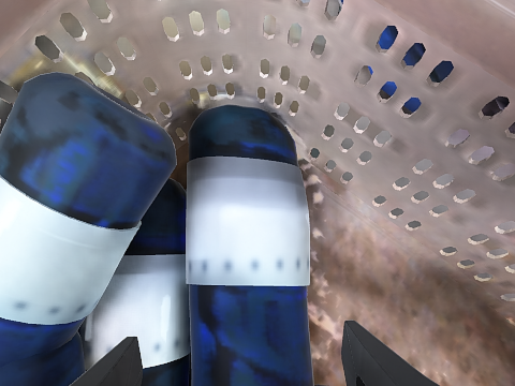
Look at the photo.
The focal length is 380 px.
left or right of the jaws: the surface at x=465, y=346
right
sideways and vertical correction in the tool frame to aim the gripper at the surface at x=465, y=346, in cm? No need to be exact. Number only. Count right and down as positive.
[10, 5]
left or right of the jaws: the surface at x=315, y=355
right
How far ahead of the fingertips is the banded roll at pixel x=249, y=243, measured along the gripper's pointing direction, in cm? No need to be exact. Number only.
3
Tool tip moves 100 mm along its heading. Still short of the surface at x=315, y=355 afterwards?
Nope.
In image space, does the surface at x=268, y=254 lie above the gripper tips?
Yep.
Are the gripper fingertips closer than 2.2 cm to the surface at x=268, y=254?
Nope.
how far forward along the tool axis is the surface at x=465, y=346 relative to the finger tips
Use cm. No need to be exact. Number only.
4
